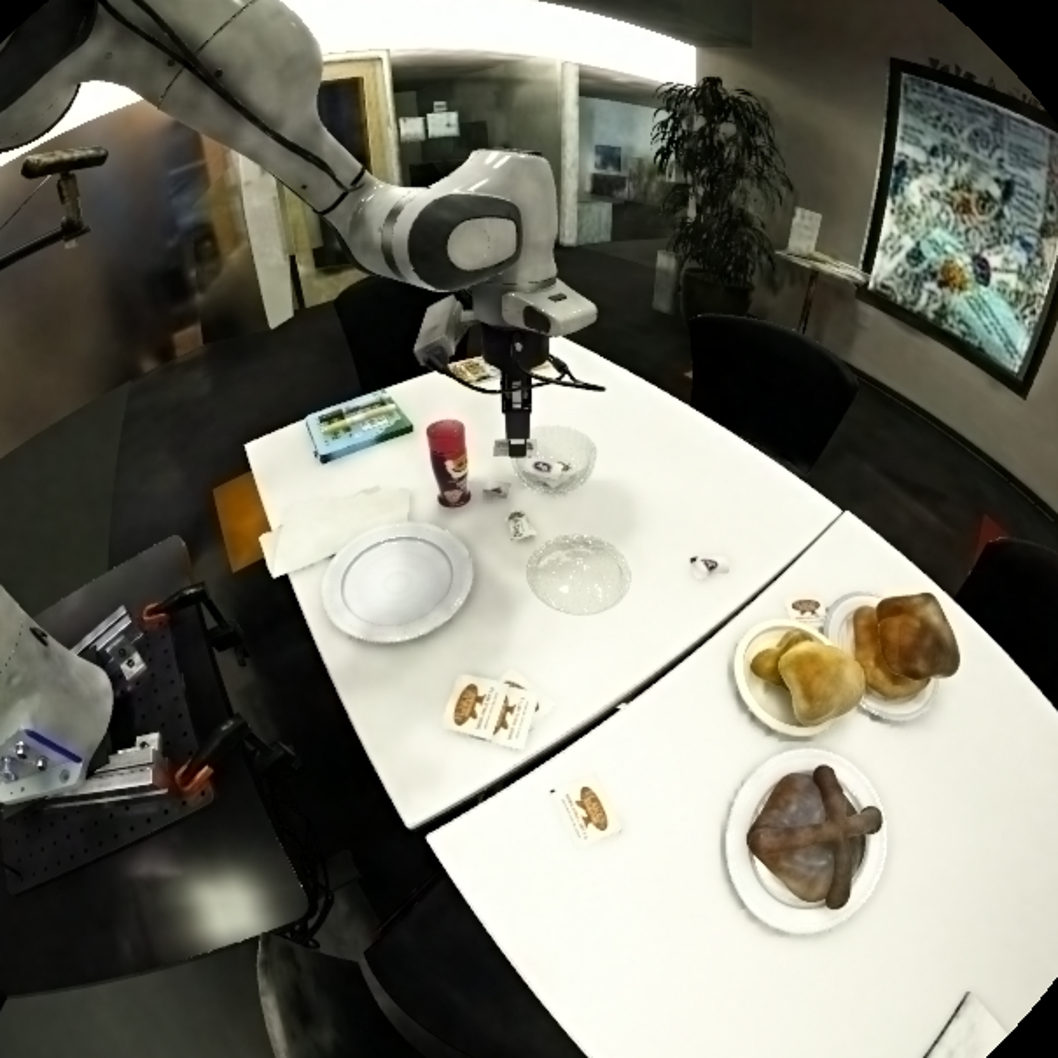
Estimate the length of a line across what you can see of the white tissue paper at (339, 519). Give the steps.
Physical size ≈ 23.0 cm
Endpoints: (262, 550), (409, 491)
Apparent size = √((409 - 262)² + (550 - 491)²) = 158 px
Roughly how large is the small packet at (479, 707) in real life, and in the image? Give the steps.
Physical size ≈ 5.5 cm
Endpoints: (449, 697), (500, 714)
Apparent size = √((500 - 449)² + (714 - 697)²) = 54 px
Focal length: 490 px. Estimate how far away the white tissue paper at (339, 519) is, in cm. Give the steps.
Depth = focal length × physical size / apparent size = 490 × 23.0 / 158 = 71.3 cm
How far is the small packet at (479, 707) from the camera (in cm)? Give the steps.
Depth = focal length × physical size / apparent size = 490 × 5.5 / 54 = 49.9 cm
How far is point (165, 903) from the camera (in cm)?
30.9
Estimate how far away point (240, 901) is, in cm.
32.4
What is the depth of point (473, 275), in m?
0.361
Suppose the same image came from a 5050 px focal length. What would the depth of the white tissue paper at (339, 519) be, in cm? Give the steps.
Depth = focal length × physical size / apparent size = 5050 × 23.0 / 158 = 735.1 cm
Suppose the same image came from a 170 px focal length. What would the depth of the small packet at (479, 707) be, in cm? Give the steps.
Depth = focal length × physical size / apparent size = 170 × 5.5 / 54 = 17.3 cm
